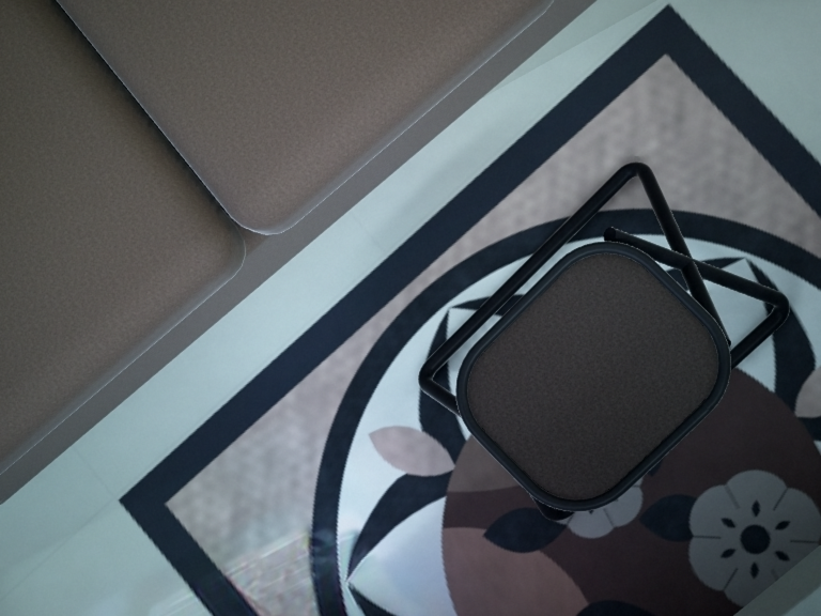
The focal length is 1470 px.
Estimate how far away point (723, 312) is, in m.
2.288
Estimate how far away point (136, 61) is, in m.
1.993
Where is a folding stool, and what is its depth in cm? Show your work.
Location: (598, 324)
Endpoints: (495, 459), (695, 259)
Span in pixels = sqrt((695 - 495)^2 + (459 - 259)^2) = 283 px
Actual span: about 41.2 cm
Distance = focal length * actual span / span in pixels = 1470 * 41.2 / 283 = 214.0 cm
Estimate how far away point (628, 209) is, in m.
2.318
